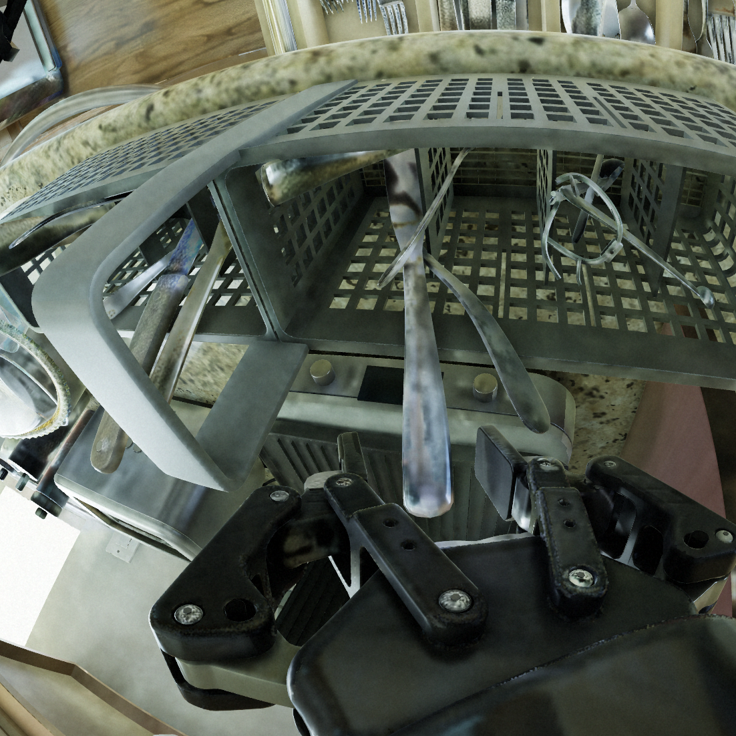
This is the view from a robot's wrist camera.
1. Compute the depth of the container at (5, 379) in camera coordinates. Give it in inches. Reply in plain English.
The container at (5, 379) has a depth from the camera of 16.6 in.
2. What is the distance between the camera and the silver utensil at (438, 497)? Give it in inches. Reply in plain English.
The scene depth at the silver utensil at (438, 497) is 6.1 in.
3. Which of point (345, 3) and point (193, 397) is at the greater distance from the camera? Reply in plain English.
Between point (345, 3) and point (193, 397), the one lying at greater depth is point (193, 397).
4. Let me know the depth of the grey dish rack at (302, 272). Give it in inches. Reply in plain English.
The estimated depth of the grey dish rack at (302, 272) from the camera is 8.3 in.
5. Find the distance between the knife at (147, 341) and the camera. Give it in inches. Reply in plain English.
In this image, the depth of the knife at (147, 341) is roughly 8.1 in.
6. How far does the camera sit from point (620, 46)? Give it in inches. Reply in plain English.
From the viewpoint of this photo, point (620, 46) is 6.6 in away.
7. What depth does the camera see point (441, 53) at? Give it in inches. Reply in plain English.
From where the picture was taken, point (441, 53) is about 7.9 in away.
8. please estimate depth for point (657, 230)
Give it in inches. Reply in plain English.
Measured from the camera, point (657, 230) is 6.6 in away.
